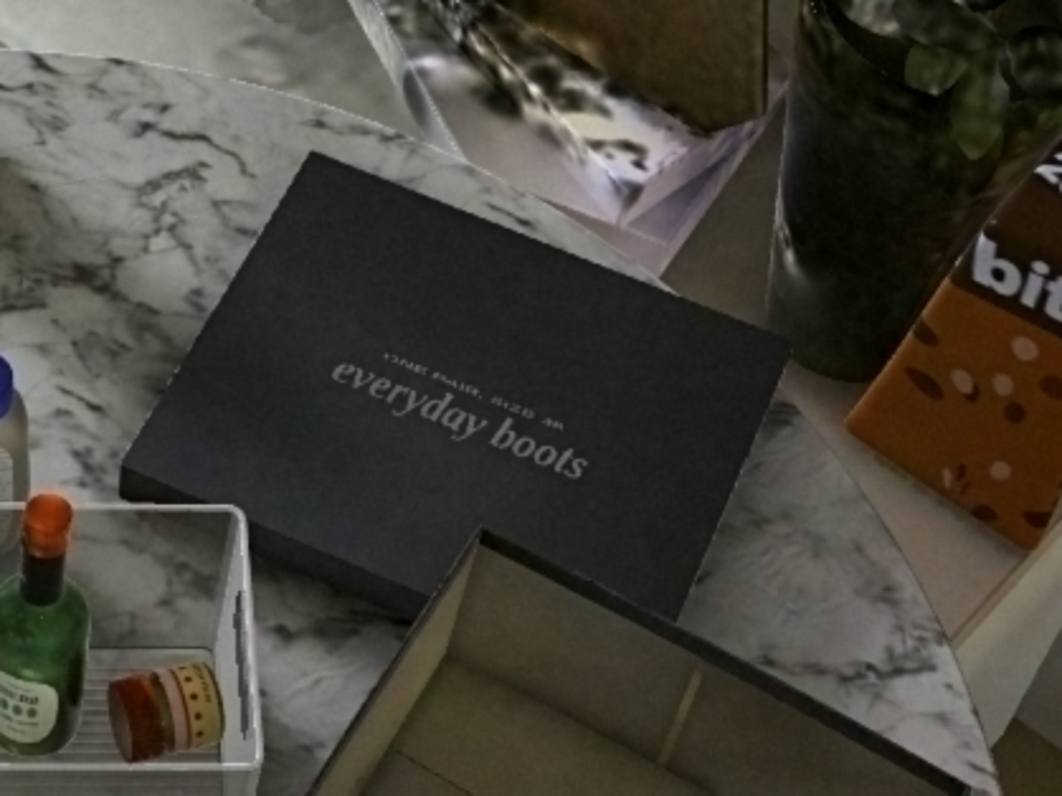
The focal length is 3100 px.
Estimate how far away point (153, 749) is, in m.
1.554
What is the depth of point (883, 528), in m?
1.736
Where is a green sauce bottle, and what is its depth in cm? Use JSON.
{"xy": [39, 723], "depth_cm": 154.4}
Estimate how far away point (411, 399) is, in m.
1.717
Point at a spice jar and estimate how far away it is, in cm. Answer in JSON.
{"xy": [171, 716], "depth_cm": 155.3}
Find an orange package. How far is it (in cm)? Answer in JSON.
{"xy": [944, 401], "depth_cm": 186.5}
